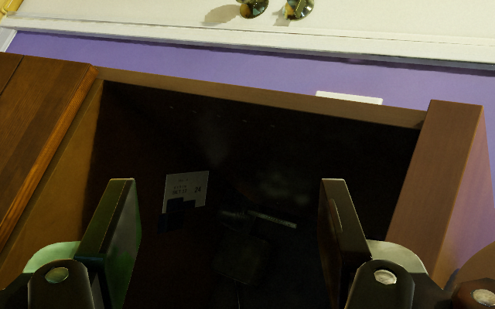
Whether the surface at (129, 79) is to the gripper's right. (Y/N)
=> N
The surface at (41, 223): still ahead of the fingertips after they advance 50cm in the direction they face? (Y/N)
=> N
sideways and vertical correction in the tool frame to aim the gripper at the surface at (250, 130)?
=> The in-plane displacement from the gripper axis to the surface at (250, 130) amounts to 0.9cm right and 13.0cm down.
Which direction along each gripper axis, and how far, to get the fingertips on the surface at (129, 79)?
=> It's 11.7cm left, 9.4cm down and 36.2cm forward in the gripper's frame.
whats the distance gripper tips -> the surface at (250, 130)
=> 34.4cm, roughly.
